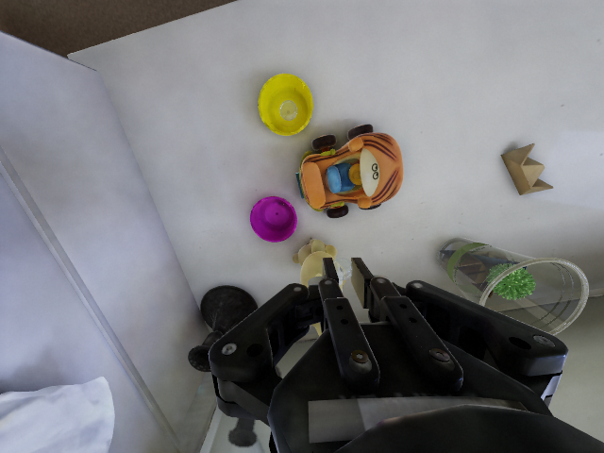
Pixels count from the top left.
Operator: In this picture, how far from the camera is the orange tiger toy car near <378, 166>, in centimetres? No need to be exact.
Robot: Looks like 22 cm.
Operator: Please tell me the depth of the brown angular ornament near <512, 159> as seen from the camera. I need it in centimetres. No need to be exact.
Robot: Close to 26 cm.
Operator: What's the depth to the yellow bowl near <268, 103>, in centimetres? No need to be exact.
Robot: Maybe 25 cm.
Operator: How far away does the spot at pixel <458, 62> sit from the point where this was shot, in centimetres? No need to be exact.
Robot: That's 24 cm.
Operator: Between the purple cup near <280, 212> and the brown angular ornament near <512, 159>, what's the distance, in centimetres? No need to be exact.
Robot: Straight line: 29 cm.
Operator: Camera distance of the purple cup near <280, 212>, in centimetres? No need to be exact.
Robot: Approximately 29 cm.
